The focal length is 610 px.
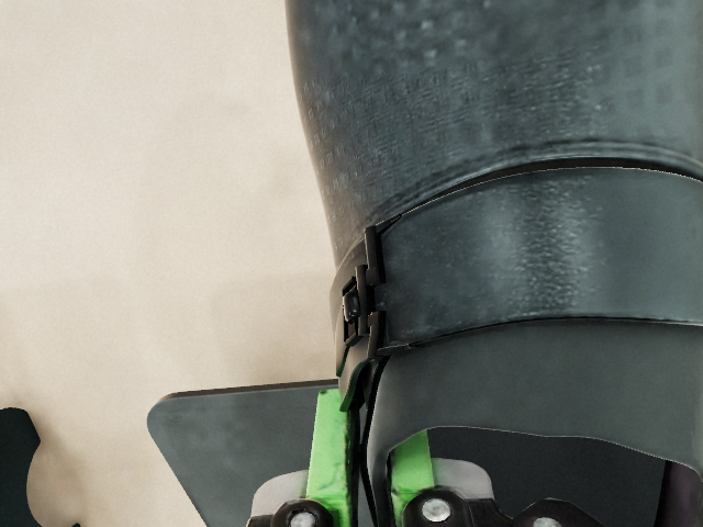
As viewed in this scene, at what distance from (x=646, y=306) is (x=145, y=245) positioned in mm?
352

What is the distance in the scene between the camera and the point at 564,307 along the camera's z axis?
0.281ft

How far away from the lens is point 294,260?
37.7cm

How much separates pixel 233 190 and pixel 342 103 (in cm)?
25.1

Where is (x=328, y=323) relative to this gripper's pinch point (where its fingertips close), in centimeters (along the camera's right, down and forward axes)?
(-2.0, -0.2, 23.6)

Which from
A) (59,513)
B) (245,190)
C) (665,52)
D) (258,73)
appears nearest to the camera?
(665,52)

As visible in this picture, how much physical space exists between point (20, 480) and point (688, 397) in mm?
476

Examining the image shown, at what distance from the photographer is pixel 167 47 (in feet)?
1.123

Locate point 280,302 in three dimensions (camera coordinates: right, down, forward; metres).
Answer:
(-0.045, 0.025, 0.389)

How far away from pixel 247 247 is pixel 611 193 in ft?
1.010

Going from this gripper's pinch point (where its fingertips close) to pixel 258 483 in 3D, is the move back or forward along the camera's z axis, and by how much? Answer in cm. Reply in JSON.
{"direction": "forward", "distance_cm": 15.3}

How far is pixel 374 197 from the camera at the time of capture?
118 millimetres

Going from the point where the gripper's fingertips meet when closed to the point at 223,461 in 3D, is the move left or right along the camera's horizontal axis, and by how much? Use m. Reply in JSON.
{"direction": "left", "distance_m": 0.069}

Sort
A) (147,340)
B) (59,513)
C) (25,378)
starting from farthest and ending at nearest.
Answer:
(59,513), (25,378), (147,340)

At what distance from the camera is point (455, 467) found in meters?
0.123

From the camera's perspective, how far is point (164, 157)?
0.366m

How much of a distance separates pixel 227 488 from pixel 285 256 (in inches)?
5.44

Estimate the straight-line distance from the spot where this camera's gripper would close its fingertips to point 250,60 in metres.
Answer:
0.248

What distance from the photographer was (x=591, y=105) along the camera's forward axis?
0.310ft

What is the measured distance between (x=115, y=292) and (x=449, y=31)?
351 mm

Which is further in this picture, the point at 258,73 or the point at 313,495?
the point at 258,73

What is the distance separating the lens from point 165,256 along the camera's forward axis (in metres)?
0.390

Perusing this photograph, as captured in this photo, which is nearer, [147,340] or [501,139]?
[501,139]

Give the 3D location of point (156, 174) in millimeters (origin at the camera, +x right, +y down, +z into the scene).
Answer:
(-119, -55, 371)

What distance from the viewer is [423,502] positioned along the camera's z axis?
4.33 inches

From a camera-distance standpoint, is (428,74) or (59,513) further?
(59,513)

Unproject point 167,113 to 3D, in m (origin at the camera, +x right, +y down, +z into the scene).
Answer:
(-0.108, -0.088, 0.356)
